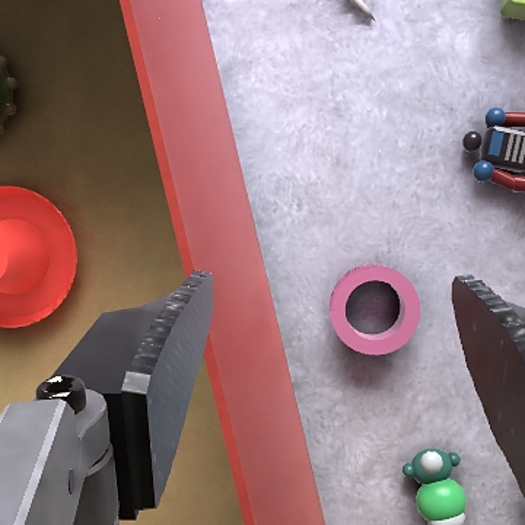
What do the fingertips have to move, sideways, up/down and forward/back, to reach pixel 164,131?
left by 5 cm, up by 3 cm and forward by 5 cm
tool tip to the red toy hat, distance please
18 cm
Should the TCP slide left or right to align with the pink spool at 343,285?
right
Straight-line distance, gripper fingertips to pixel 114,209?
18 cm
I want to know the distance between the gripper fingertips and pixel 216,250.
8 cm
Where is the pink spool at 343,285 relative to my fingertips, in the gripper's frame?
right by 1 cm, down by 5 cm and forward by 14 cm
